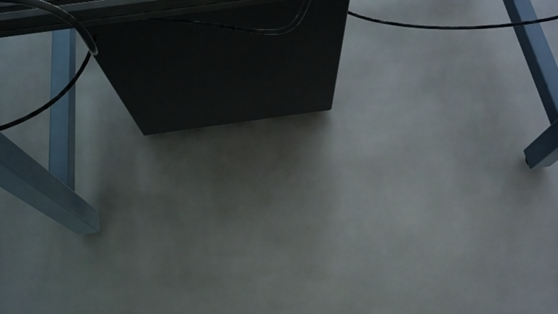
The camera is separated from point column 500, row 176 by 3.9 ft.
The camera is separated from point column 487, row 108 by 4.1 ft.
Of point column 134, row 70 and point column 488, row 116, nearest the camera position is point column 134, row 70.
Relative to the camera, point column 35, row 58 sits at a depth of 4.4 ft.
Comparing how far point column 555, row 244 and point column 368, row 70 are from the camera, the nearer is point column 555, row 244.
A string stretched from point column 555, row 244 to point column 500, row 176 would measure 0.6 ft.
